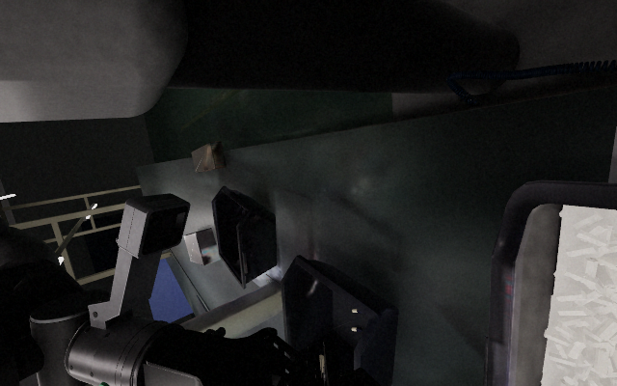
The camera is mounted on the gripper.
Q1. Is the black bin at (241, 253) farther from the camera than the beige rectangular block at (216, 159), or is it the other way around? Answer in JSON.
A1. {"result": "beige rectangular block"}

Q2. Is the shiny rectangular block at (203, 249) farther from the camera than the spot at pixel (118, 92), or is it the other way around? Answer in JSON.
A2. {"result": "shiny rectangular block at (203, 249)"}

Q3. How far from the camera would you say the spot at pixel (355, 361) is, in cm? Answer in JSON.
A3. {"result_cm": 21.9}

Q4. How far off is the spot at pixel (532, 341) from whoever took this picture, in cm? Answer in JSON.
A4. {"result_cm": 14.1}

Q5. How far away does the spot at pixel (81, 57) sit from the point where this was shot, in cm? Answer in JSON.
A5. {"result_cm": 11.8}

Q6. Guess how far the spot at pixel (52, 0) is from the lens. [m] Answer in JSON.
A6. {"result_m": 0.102}

